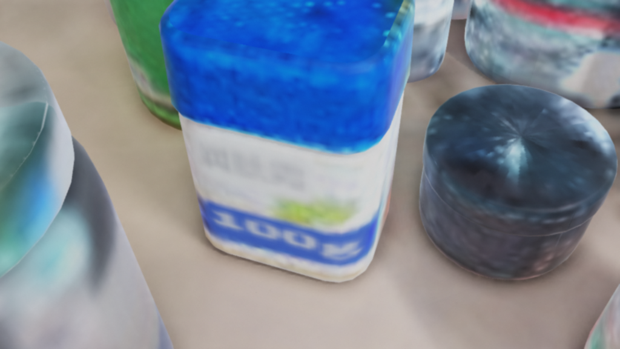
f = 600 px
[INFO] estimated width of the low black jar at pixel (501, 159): 53 millimeters.
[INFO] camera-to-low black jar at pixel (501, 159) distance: 178 millimeters.
